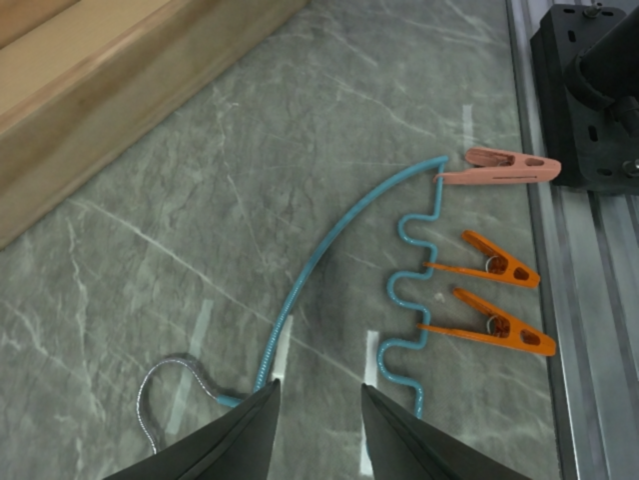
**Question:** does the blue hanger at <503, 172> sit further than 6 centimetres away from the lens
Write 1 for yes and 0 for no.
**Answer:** 1

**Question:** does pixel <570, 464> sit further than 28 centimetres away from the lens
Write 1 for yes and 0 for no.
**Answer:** 0

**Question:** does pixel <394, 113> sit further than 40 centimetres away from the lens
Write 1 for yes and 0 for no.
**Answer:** 0

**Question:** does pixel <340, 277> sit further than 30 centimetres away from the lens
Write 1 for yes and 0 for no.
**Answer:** 0

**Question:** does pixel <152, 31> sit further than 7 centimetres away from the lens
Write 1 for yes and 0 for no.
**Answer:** 1

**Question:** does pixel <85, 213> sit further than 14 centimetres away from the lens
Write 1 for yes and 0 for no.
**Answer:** 1

